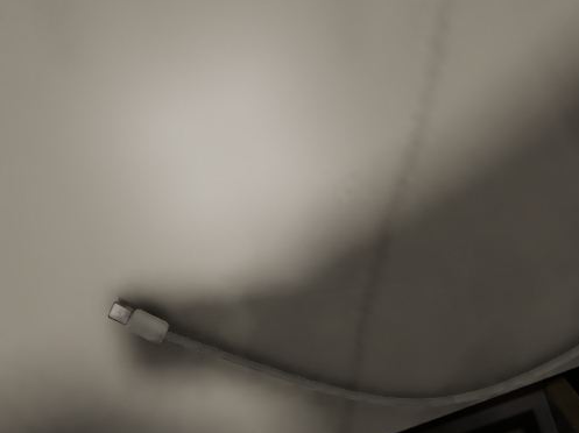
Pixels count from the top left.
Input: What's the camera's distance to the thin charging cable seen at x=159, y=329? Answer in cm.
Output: Roughly 22.4 centimetres.
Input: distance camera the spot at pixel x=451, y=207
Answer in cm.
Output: I'd estimate 21.7 centimetres.
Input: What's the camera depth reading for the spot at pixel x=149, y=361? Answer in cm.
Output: Maybe 23.3 centimetres.
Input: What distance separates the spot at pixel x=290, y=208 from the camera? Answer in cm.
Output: I'd estimate 22.0 centimetres.
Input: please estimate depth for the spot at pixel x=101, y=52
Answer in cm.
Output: Roughly 21.2 centimetres from the viewpoint.
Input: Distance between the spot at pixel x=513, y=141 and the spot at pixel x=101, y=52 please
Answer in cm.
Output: Looks like 13.1 centimetres.
